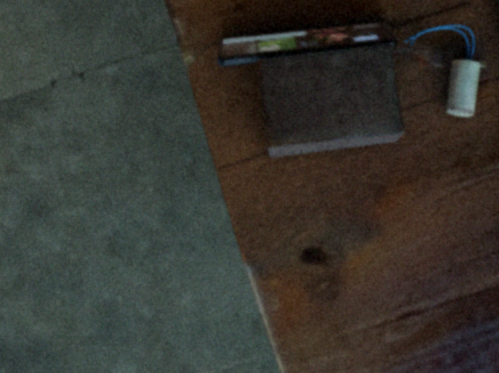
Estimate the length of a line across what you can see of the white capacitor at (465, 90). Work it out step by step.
True span ≈ 5.6 cm
Edge pixels: (462, 116), (469, 60)
Span in pixels = √((469 − 462)² + (116 − 60)²) = 56 px
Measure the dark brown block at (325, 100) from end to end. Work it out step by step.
True span ≈ 12.6 cm
Edge pixels: (263, 108), (398, 91)
Span in pixels = √((398 − 263)² + (108 − 91)²) = 136 px
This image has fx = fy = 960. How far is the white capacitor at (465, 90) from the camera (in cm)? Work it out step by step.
Distance = focal length × true span ÷ span in pixels = 960 × 5.6 ÷ 56 = 96.0 cm
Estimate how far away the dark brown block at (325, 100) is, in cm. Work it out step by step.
Distance = focal length × true span ÷ span in pixels = 960 × 12.6 ÷ 136 = 88.9 cm
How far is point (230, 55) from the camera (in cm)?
91.0
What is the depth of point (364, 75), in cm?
89.2
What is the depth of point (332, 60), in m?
0.894
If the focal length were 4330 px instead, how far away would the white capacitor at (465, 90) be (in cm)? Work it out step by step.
Distance = focal length × true span ÷ span in pixels = 4330 × 5.6 ÷ 56 = 433.0 cm
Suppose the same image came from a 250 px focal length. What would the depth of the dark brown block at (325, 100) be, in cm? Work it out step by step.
Distance = focal length × true span ÷ span in pixels = 250 × 12.6 ÷ 136 = 23.2 cm
